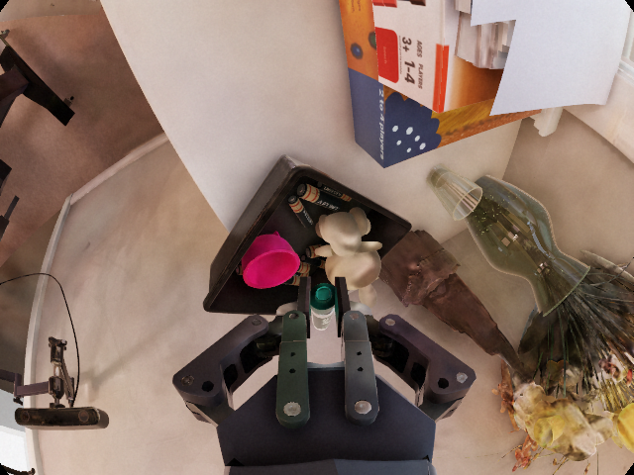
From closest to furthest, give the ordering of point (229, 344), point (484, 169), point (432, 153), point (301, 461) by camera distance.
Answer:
point (301, 461)
point (229, 344)
point (432, 153)
point (484, 169)

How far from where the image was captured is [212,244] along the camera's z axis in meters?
0.590

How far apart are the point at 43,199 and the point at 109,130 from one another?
59.3 centimetres

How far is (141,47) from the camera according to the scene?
4.30 inches

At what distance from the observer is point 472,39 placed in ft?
0.266

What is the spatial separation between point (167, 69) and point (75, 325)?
0.780 m

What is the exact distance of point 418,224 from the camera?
393 millimetres

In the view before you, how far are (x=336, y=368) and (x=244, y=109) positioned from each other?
174 millimetres

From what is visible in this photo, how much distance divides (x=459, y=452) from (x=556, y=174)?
44.9 cm

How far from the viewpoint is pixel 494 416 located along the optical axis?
28.3 cm

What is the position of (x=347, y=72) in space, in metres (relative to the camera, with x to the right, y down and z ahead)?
(0.024, -0.129, 0.181)

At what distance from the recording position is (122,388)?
396mm

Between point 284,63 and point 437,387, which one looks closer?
point 437,387

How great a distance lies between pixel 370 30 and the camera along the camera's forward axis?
4.97 inches

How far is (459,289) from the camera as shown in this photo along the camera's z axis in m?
0.340

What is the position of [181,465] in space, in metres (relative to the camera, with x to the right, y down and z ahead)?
(-0.233, 0.393, 0.300)
